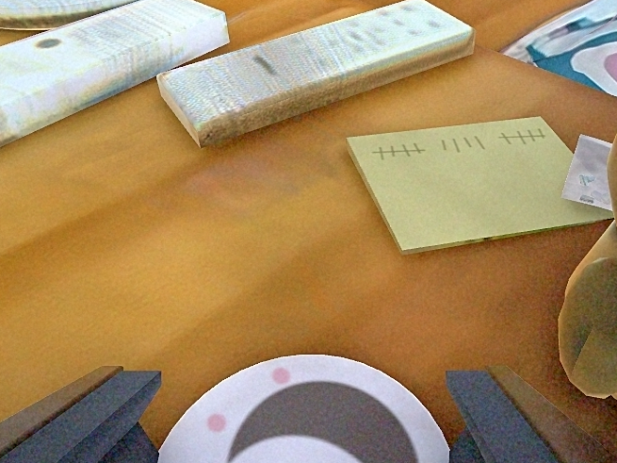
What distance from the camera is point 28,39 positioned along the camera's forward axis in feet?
0.84

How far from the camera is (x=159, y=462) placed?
10.8cm

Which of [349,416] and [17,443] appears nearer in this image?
[17,443]

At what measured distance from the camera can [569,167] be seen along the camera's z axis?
193mm

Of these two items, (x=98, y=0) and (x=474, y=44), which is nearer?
(x=474, y=44)

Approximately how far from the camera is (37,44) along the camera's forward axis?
9.91 inches

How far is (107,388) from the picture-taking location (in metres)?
0.10

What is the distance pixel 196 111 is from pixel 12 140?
0.07 meters

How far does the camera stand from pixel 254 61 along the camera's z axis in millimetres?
241

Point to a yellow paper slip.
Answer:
[482, 175]

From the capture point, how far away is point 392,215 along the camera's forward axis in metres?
0.18

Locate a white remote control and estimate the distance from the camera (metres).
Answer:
[433,35], 0.250 metres

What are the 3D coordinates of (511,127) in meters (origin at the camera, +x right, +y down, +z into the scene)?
(0.077, -0.039, 0.210)

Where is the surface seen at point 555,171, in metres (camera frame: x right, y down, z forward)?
(0.086, -0.021, 0.192)

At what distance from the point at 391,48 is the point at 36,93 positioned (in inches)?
5.64

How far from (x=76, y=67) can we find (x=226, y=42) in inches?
2.94

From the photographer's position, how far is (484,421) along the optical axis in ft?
0.27

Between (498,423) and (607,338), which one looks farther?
(607,338)

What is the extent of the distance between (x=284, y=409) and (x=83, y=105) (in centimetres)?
17.8
